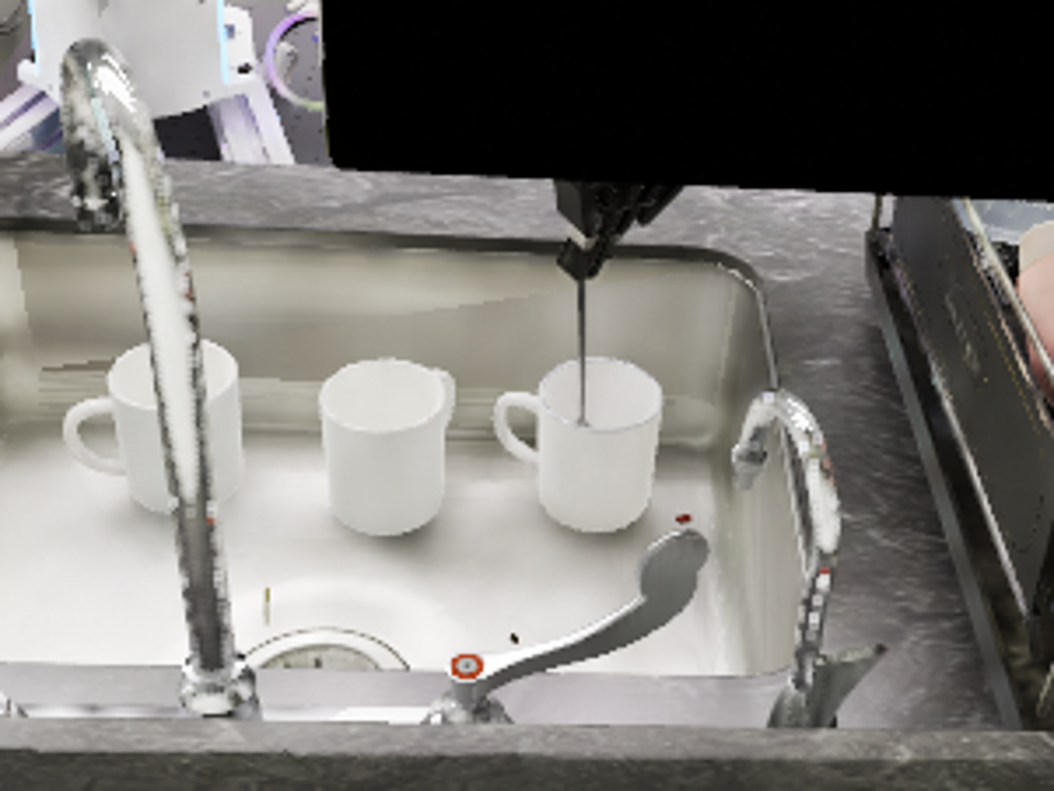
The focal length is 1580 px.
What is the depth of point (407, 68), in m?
0.400
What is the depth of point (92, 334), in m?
1.071
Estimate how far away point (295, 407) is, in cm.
110.5
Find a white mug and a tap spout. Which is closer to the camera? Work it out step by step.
White mug: at (390, 481), depth ≈ 98.4 cm
Tap spout: at (92, 99), depth ≈ 54.0 cm
Compare the depths: 54.0 < 98.4
Closer to the camera: tap spout
